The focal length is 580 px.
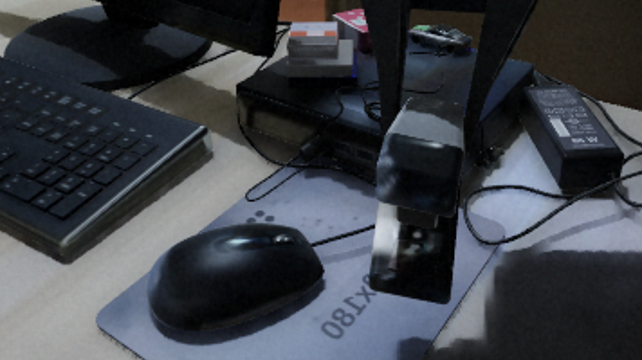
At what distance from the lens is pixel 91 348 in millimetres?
324

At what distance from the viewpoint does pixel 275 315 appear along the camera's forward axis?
333mm

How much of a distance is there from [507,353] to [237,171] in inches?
9.71

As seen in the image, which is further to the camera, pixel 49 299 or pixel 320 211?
pixel 320 211

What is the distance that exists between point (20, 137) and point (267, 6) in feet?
0.741

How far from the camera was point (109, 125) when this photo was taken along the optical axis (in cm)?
48.3

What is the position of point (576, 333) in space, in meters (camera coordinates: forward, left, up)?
(0.317, -0.144, -0.087)

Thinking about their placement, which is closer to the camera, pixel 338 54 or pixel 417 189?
pixel 417 189

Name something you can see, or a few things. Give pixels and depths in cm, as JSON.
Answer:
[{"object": "black keyboard", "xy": [78, 150], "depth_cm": 45.9}, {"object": "black mouse", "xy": [208, 287], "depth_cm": 31.8}, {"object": "black power adapter", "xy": [547, 103], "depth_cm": 46.8}]

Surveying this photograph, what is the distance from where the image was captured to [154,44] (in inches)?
24.59

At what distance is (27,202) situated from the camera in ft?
1.354

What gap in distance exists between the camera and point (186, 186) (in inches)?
17.54

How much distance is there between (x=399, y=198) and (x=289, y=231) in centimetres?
19.6

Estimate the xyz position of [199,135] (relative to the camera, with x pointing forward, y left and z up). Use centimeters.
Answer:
(46.4, 9.5, 3.4)

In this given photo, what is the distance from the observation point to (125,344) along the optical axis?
0.321 metres

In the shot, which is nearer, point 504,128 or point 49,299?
point 49,299

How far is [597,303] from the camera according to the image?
33.5 cm

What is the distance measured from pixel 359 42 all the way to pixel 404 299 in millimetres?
281
